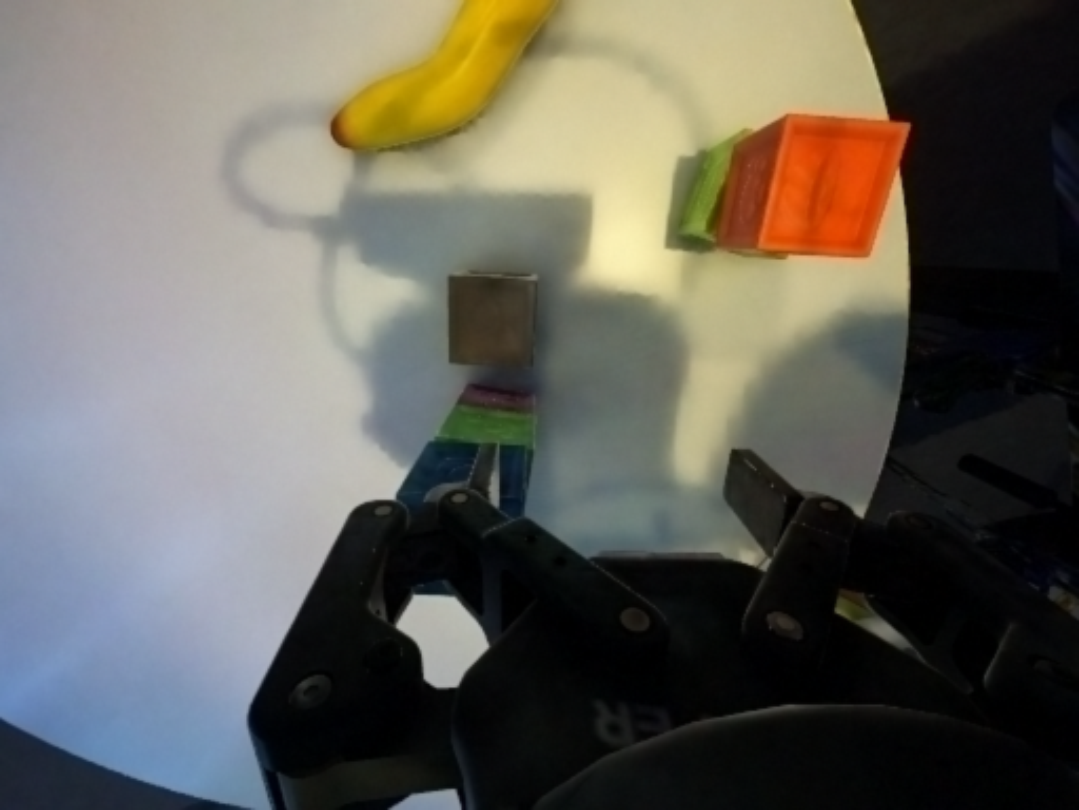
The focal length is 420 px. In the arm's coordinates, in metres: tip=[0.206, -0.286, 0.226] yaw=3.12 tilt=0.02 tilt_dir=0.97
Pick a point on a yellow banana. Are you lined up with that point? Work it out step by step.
Yellow banana: pixel (487, 39)
Spot straight below the gripper: (577, 357)
Offset right in the image ≈ -0.062 m
Offset up in the image ≈ 0.180 m
Image right, in the arm's axes = (cos(yaw), sin(yaw)) = (cos(3.12), sin(3.12)) = (-1.000, 0.022)
Image up, in the arm's axes = (-sin(yaw), cos(yaw)) = (-0.022, -1.000)
Move = offset right × image right + offset up × image up = -0.062 × (-1.000, 0.022) + 0.180 × (-0.022, -1.000) = (0.058, -0.181) m
New position = tip + move = (0.206, -0.286) + (0.058, -0.181) = (0.264, -0.467) m
Length of the move = √(0.058² + (-0.181)²) = 0.190 m
Lined up (within 0.02 m)? 0.190 ≥ 0.02, so no
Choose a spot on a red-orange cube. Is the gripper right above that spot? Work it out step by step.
Red-orange cube: pixel (785, 199)
Spot straight below the gripper: (577, 357)
Offset right in the image ≈ 0.079 m
Offset up in the image ≈ 0.101 m
Image right, in the arm's axes = (cos(yaw), sin(yaw)) = (cos(3.12), sin(3.12)) = (-1.000, 0.022)
Image up, in the arm's axes = (-sin(yaw), cos(yaw)) = (-0.022, -1.000)
Move = offset right × image right + offset up × image up = 0.079 × (-1.000, 0.022) + 0.101 × (-0.022, -1.000) = (-0.081, -0.099) m
New position = tip + move = (0.206, -0.286) + (-0.081, -0.099) = (0.125, -0.385) m
Length of the move = √((-0.081)² + (-0.099)²) = 0.128 m
Lined up (within 0.02 m)? 0.128 ≥ 0.02, so no
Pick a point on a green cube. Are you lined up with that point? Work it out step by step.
Green cube: pixel (462, 427)
Spot straight below the gripper: (577, 357)
Offset right in the image ≈ -0.074 m
Offset up in the image ≈ -0.024 m
Image right, in the arm's axes = (cos(yaw), sin(yaw)) = (cos(3.12), sin(3.12)) = (-1.000, 0.022)
Image up, in the arm's axes = (-sin(yaw), cos(yaw)) = (-0.022, -1.000)
Move = offset right × image right + offset up × image up = -0.074 × (-1.000, 0.022) + (-0.024) × (-0.022, -1.000) = (0.075, 0.022) m
New position = tip + move = (0.206, -0.286) + (0.075, 0.022) = (0.281, -0.264) m
Length of the move = √(0.075² + 0.022²) = 0.078 m
Lined up (within 0.02 m)? 0.078 ≥ 0.02, so no
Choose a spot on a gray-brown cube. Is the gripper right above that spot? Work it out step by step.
Gray-brown cube: pixel (502, 336)
Spot straight below the gripper: (577, 357)
Offset right in the image ≈ -0.053 m
Offset up in the image ≈ 0.024 m
Image right, in the arm's axes = (cos(yaw), sin(yaw)) = (cos(3.12), sin(3.12)) = (-1.000, 0.022)
Image up, in the arm's axes = (-sin(yaw), cos(yaw)) = (-0.022, -1.000)
Move = offset right × image right + offset up × image up = -0.053 × (-1.000, 0.022) + 0.024 × (-0.022, -1.000) = (0.052, -0.025) m
New position = tip + move = (0.206, -0.286) + (0.052, -0.025) = (0.258, -0.311) m
Length of the move = √(0.052² + (-0.025)²) = 0.058 m
Lined up (within 0.02 m)? 0.058 ≥ 0.02, so no
